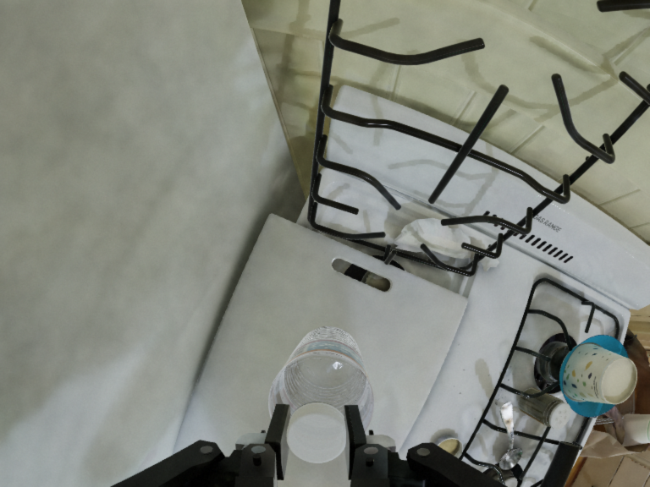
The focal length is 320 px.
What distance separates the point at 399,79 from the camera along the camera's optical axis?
31.0 centimetres

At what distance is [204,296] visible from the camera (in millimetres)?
333

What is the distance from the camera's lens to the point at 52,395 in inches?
5.10

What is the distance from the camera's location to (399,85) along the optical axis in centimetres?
31.9

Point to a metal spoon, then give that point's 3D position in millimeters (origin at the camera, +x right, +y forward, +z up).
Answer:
(515, 456), at (307, 374, -346)

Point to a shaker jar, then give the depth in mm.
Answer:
[537,411], 339 mm

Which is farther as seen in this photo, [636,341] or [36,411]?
[636,341]

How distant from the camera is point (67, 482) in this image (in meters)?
0.14

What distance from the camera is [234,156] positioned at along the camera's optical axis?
11.12 inches

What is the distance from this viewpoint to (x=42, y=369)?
4.76 inches

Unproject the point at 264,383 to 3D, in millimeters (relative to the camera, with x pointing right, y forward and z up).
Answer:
(-78, 381, -180)

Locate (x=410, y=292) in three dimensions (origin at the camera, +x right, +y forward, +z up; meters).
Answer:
(0.109, 0.394, -0.062)

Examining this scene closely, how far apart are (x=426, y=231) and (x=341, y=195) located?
127mm

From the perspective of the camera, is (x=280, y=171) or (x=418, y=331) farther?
(x=280, y=171)

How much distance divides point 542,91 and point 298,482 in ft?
1.74

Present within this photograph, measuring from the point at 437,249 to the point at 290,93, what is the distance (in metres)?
0.30

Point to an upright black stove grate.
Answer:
(380,54)

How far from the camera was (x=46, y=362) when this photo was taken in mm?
124

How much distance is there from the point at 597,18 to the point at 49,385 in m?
0.43

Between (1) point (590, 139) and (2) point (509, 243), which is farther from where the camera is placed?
(2) point (509, 243)
